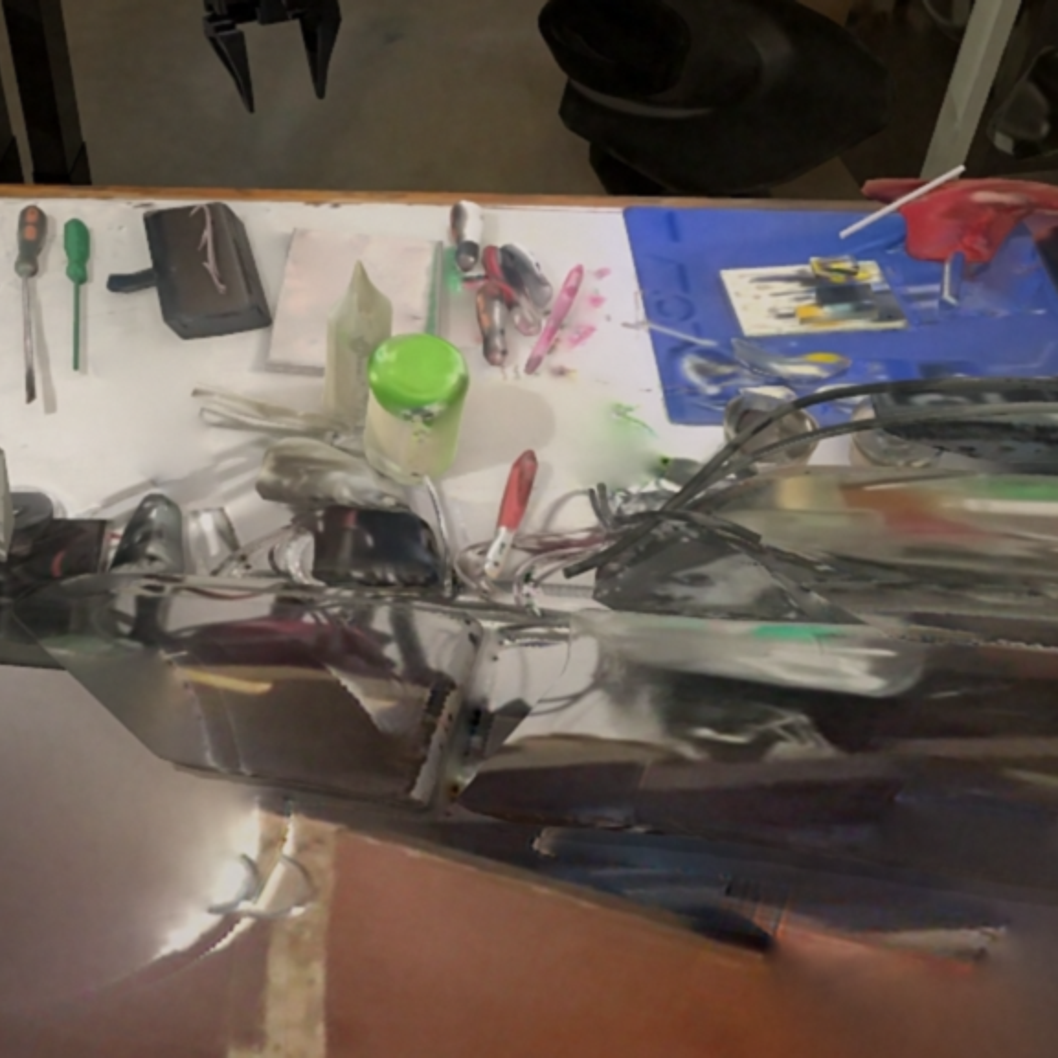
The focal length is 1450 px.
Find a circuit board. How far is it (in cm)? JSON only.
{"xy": [864, 302], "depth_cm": 132.0}
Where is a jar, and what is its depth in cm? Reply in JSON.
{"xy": [417, 412], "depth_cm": 110.7}
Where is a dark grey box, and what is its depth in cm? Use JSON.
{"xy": [182, 289], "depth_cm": 129.2}
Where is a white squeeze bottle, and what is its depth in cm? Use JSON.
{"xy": [344, 349], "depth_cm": 115.2}
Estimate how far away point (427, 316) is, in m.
1.30
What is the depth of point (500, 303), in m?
1.30
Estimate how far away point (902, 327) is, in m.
1.32
